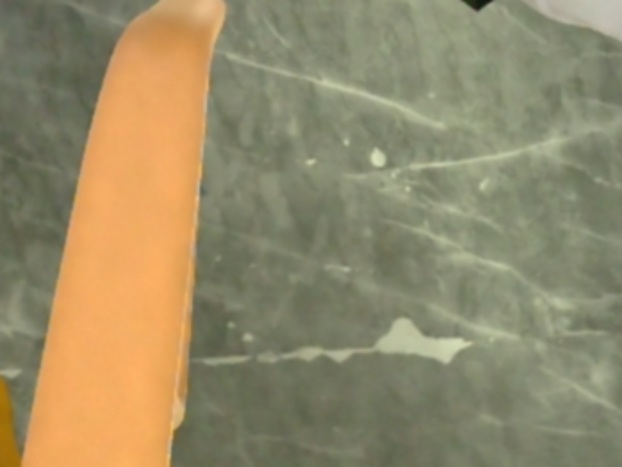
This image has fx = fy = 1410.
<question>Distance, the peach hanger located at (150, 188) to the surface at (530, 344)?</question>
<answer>Close to 47.8cm.</answer>
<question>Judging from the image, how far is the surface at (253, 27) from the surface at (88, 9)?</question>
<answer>About 7.4cm, straight-line.</answer>
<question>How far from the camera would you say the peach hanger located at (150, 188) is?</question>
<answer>12.8cm, roughly.</answer>
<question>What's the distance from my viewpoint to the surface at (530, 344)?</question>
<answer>That's 59.1cm.</answer>
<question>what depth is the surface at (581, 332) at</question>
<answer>About 59.4cm.</answer>
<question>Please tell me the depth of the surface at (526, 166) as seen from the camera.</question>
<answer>61.5cm or so.</answer>
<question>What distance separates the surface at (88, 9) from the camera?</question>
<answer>62.6cm or so.</answer>
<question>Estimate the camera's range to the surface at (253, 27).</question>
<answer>Roughly 62.8cm.</answer>
